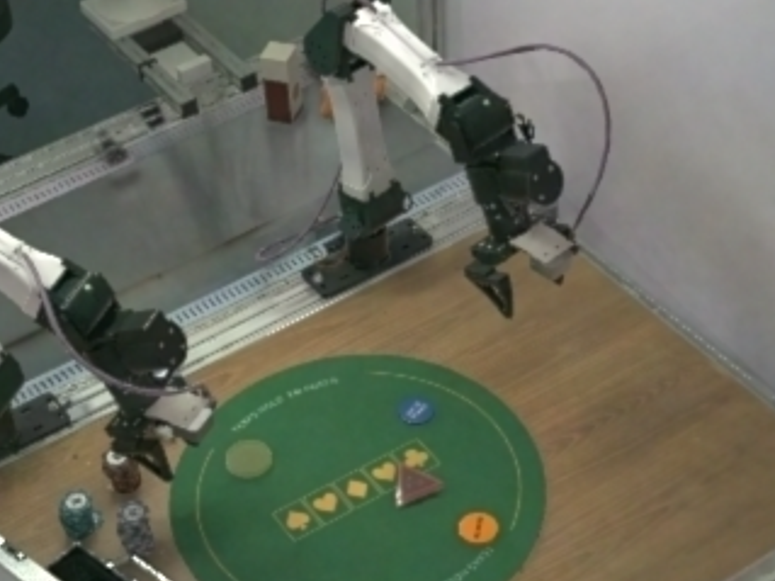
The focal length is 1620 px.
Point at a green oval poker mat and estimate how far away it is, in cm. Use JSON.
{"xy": [343, 557], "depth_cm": 201.8}
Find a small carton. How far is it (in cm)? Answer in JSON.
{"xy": [290, 108], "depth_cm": 264.2}
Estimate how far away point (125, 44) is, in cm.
282.3
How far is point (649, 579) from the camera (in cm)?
196.3
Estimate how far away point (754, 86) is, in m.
1.983
